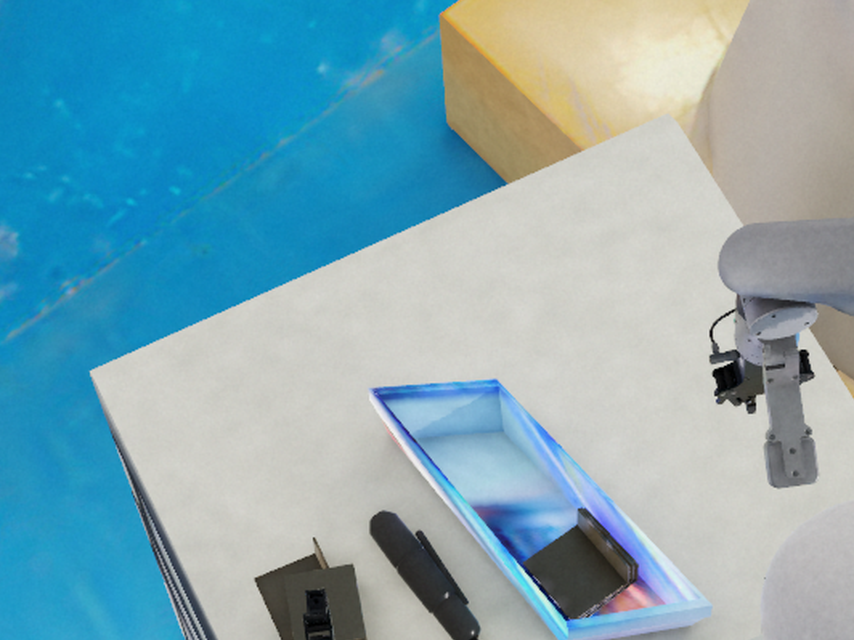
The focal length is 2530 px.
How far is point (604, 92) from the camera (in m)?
3.340
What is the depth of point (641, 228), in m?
2.649
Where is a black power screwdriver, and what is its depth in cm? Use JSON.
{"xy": [426, 571], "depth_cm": 248.2}
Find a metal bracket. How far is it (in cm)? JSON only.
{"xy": [578, 558], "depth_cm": 249.0}
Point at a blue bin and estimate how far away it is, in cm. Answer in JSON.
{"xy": [519, 478], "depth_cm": 254.5}
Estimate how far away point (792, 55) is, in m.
2.861
